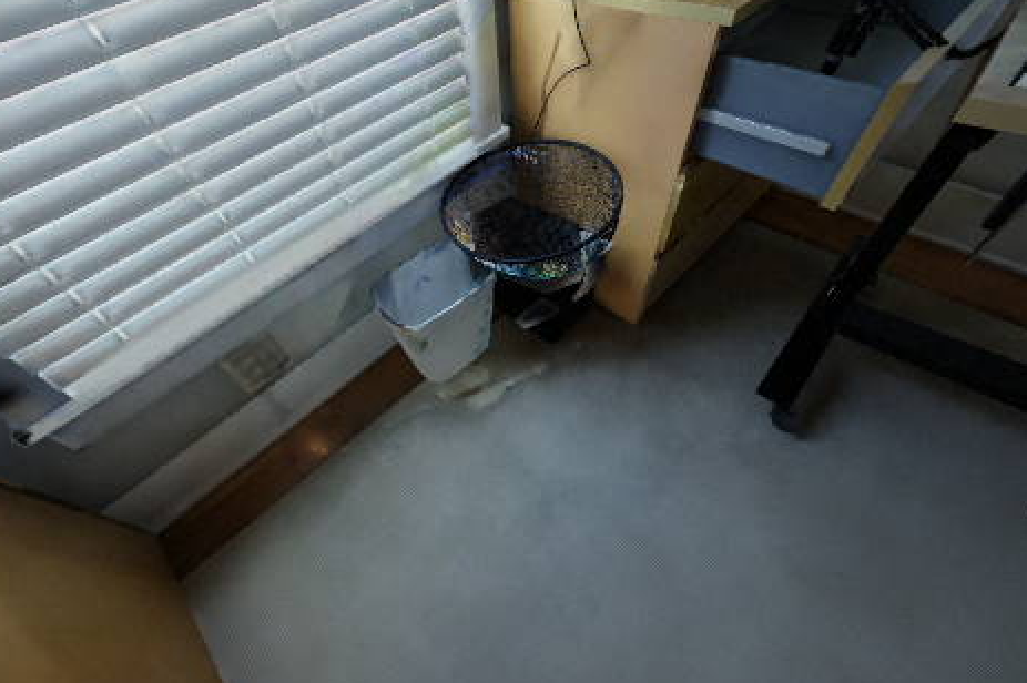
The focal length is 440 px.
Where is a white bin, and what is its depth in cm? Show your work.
Pixel: (409, 300)
Edge pixels: (411, 257), (481, 354)
Span in the image = sqrt((481 - 411)^2 + (354 - 257)^2) = 120 px
Real span: about 32.3 cm
Depth = focal length * real span / span in the image = 440 * 32.3 / 120 = 118.4 cm
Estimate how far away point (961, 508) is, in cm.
87.1
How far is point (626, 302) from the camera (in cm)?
120.7
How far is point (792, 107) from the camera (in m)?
0.69
